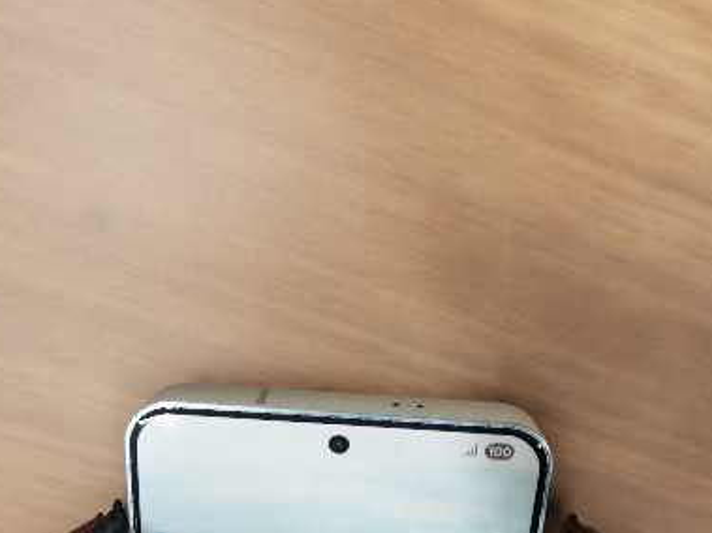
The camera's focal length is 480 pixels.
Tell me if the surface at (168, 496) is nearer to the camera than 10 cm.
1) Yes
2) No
1
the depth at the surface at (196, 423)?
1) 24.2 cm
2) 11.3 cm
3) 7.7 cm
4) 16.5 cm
3
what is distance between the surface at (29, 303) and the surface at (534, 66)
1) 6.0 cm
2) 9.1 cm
2
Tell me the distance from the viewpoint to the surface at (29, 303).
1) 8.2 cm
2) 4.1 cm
1
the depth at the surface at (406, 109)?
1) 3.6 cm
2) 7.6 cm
2
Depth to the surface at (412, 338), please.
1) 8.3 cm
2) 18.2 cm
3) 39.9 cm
1
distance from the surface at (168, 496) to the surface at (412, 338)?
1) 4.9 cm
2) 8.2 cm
1
